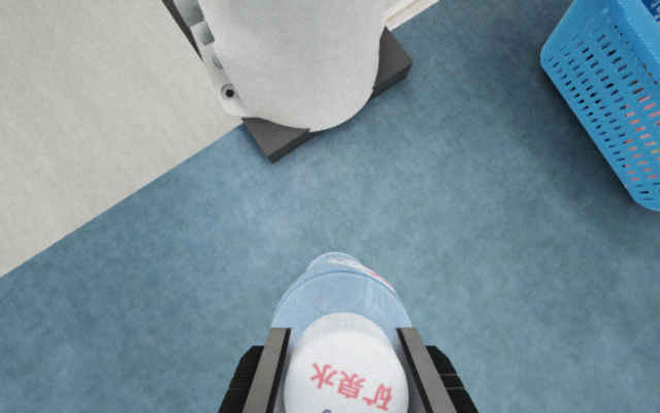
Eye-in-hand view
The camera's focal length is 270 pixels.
Measured from the camera, the blue basket at (631, 22) is 18.6 centimeters away.
The distance from the camera to the surface at (84, 21) is 110.4 centimeters.
The depth of the surface at (118, 200) is 101.6 centimeters.
